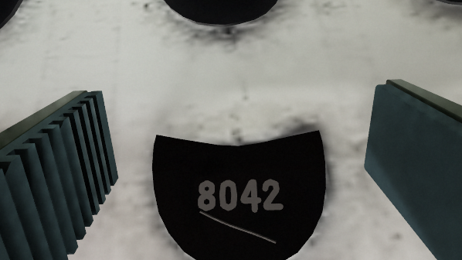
* **pixel (x=453, y=55) sideways correction:** Right 7.8 cm
* **pixel (x=453, y=55) forward separation from the jaw tips along the tool axis:** 4.2 cm
* **fingertips → pixel (x=128, y=8):** 8.0 cm
* **in-hand camera vertical offset from the gripper axis to pixel (x=453, y=55):** Up 1.2 cm
